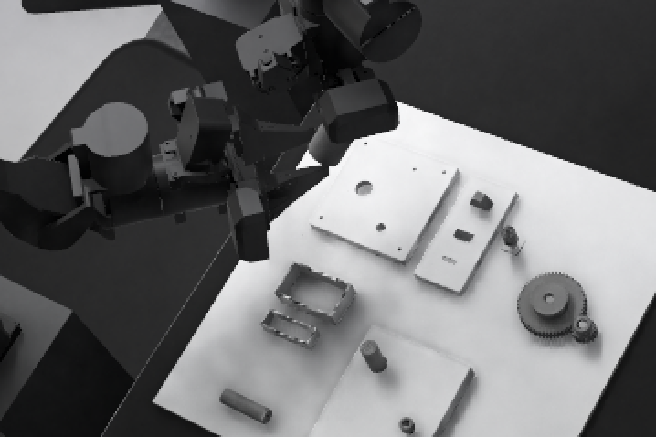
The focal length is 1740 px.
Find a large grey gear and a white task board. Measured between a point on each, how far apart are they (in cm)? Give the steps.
Large grey gear: pixel (552, 284), depth ≈ 157.1 cm
White task board: pixel (419, 256), depth ≈ 165.0 cm
Gap in the image plane ≈ 11.5 cm
Depth gap = 165.0 − 157.1 = 7.9 cm
Straight-line distance = √(gap in the image plane² + depth gap²) = √(11.5² + 7.9²) = 14.0 cm
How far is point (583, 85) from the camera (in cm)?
169.1
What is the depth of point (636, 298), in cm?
156.2
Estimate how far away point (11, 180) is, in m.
1.533
